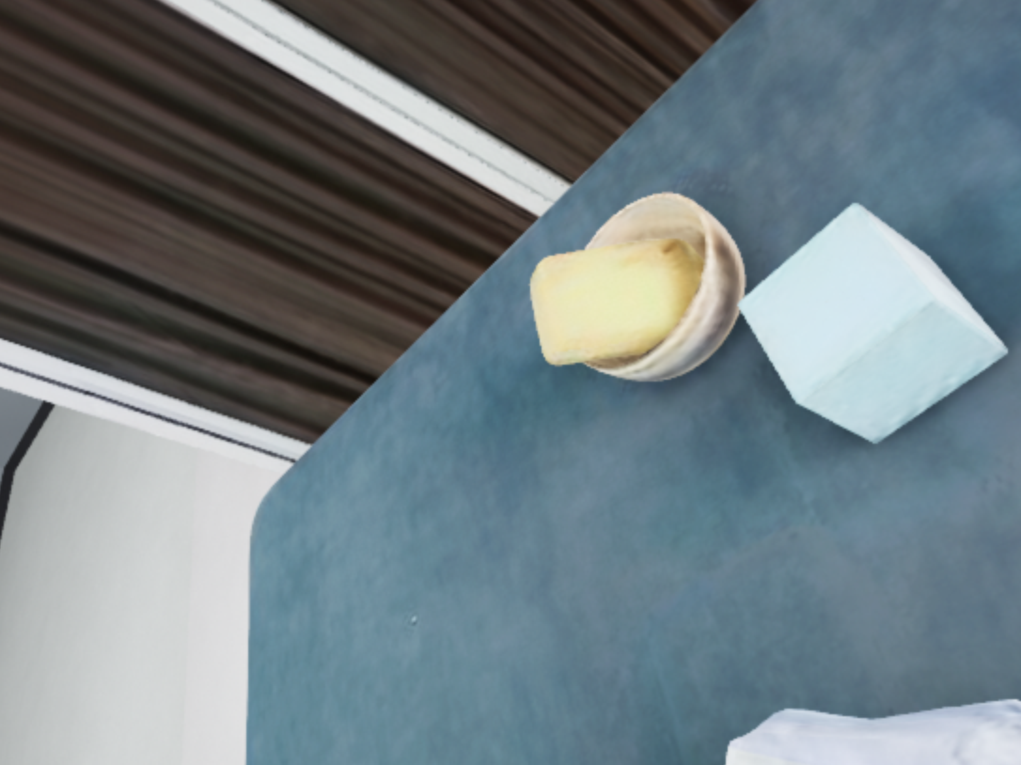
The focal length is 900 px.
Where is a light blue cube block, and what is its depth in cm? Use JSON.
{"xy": [852, 356], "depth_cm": 39.6}
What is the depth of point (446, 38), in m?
0.886
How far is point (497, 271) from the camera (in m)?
0.779
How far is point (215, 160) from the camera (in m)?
0.994
